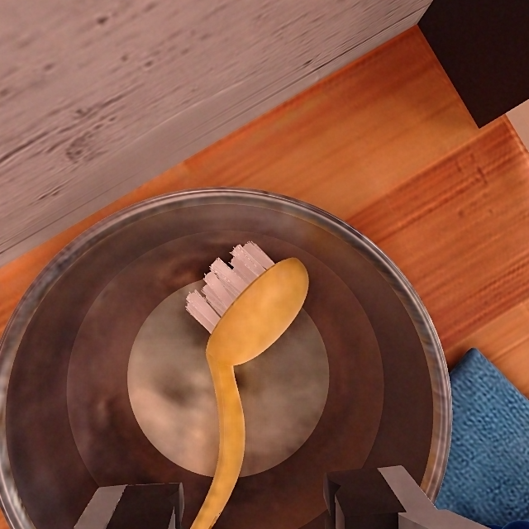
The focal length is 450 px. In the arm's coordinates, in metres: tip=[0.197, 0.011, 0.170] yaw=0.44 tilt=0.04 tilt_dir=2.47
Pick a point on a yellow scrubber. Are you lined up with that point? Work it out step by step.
Yellow scrubber: pixel (247, 289)
Going straight down, the gripper lands at: (251, 399)
Gap right in the picture ≈ 0.000 m
Gap up in the picture ≈ 0.041 m
Picture right, in the arm's axes = (cos(yaw), sin(yaw)) = (cos(0.44), sin(0.44)) = (0.905, 0.426)
Picture up, in the arm's axes = (-sin(yaw), cos(yaw)) = (-0.426, 0.905)
Move = gap right × picture right + gap up × picture up = 0.000 × (0.905, 0.426) + 0.041 × (-0.426, 0.905) = (-0.017, 0.037) m
New position = tip + move = (0.197, 0.011) + (-0.017, 0.037) = (0.180, 0.048) m
Length of the move = √((-0.017)² + 0.037²) = 0.041 m
Lined up (within 0.02 m)? 0.041 ≥ 0.02, so no
